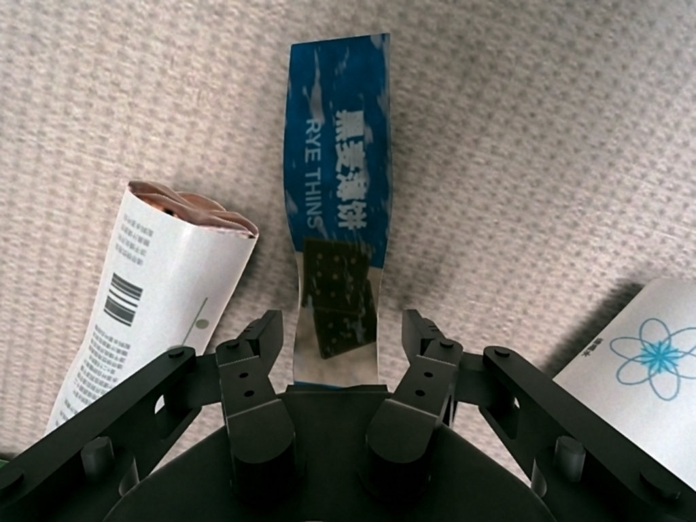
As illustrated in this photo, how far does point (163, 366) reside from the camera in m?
0.091

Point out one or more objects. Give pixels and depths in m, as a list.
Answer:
- blue food package [317, 172]: 0.116 m

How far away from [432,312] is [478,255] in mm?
47

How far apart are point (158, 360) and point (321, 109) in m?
0.114

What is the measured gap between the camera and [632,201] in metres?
0.162

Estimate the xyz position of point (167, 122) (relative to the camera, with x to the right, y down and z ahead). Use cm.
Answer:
(-10.3, -8.0, 15.4)

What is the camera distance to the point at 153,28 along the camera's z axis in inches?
5.69

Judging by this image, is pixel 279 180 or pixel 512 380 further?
pixel 279 180

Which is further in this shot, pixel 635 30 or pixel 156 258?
pixel 635 30

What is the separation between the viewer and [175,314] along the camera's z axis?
121mm

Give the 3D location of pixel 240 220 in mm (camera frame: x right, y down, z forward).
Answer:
(-57, -22, 143)

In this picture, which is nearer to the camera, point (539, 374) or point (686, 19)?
point (539, 374)

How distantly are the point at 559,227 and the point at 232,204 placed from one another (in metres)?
0.201

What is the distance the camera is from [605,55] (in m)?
0.147

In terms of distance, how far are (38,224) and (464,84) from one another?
0.267 m

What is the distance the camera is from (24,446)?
0.641ft

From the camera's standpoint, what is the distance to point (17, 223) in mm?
165

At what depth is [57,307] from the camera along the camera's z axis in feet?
0.576
